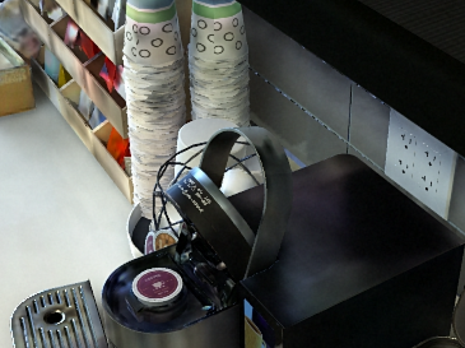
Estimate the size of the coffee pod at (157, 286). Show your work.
Actual span ~ 5.0 cm
Edges: (132, 286), (182, 286)
Span in pixels = 182 - 132 = 50 px
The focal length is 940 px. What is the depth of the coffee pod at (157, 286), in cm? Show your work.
Depth = focal length * actual span / span in pixels = 940 * 5.0 / 50 = 94.0 cm
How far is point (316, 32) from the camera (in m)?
0.694
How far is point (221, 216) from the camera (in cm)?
89.4
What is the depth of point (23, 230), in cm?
149.7
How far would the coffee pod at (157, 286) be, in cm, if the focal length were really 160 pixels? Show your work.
Depth = focal length * actual span / span in pixels = 160 * 5.0 / 50 = 16.0 cm
